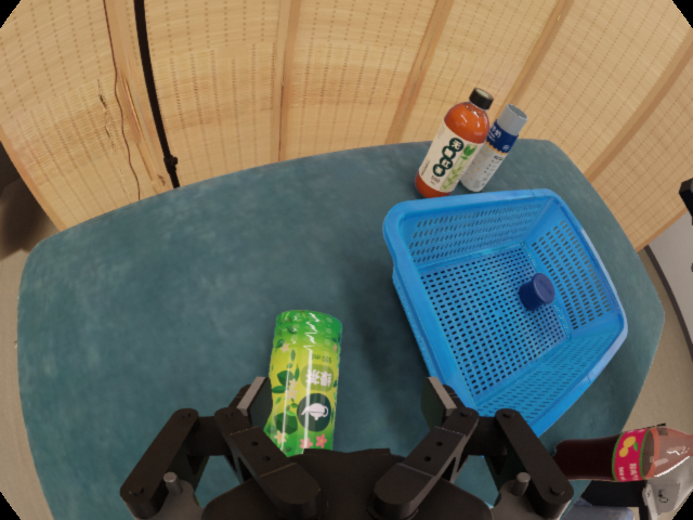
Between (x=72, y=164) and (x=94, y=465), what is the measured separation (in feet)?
3.196

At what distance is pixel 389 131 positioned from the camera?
1182 millimetres

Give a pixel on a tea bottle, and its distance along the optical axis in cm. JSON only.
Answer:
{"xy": [462, 124], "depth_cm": 32.1}

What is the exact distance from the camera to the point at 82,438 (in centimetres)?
18.3

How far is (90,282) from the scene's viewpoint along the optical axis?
0.275m

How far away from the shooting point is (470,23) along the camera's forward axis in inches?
28.99

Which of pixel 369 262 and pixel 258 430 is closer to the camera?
pixel 258 430

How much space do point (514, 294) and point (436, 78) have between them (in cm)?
97.5

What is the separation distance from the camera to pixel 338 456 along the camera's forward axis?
8.3 cm

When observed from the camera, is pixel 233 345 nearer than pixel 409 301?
No

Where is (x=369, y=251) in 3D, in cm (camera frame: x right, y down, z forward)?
(3.1, -1.1, 37.7)

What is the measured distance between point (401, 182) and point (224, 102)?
0.740 metres

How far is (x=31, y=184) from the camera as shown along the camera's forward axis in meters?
0.537

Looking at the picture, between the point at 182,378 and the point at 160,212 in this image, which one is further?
the point at 160,212

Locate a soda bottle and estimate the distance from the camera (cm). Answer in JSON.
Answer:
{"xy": [575, 452], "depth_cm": 22.4}

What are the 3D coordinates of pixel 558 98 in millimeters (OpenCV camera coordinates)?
(919, -703, 866)

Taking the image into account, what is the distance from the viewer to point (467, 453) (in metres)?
0.097

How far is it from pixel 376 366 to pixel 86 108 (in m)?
1.044

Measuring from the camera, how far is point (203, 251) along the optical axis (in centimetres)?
33.2

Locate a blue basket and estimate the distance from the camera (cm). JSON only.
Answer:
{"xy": [574, 353], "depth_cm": 29.8}
